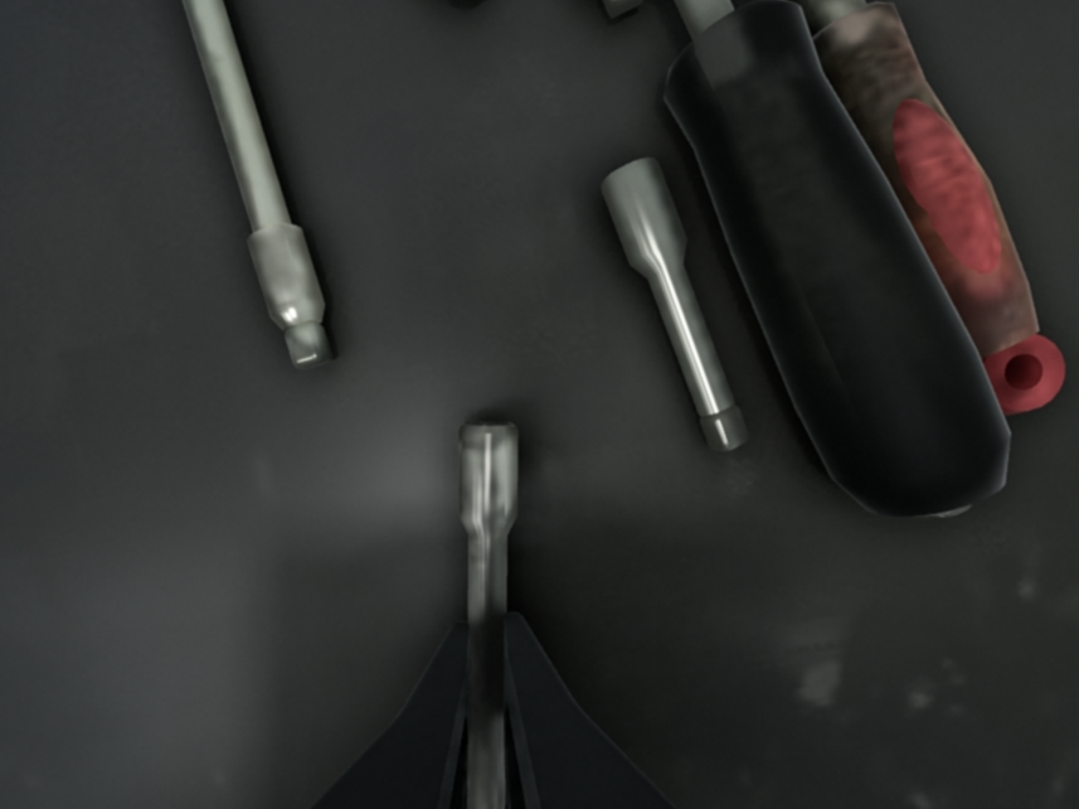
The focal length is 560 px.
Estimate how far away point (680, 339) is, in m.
0.10
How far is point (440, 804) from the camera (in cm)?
6.0
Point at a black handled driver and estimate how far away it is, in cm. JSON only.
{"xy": [834, 248], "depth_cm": 8.6}
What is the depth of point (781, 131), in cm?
8.8
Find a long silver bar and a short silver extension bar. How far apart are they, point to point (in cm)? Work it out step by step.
Long silver bar: pixel (292, 274), depth ≈ 10.3 cm
Short silver extension bar: pixel (645, 223), depth ≈ 10.0 cm
Difference in the image plane ≈ 6.4 cm
Depth difference = 10.3 - 10.0 = 0.3 cm
Distance = sqrt(difference in the image plane^2 + depth difference^2) = sqrt(6.4^2 + 0.3^2) = 6.4 cm
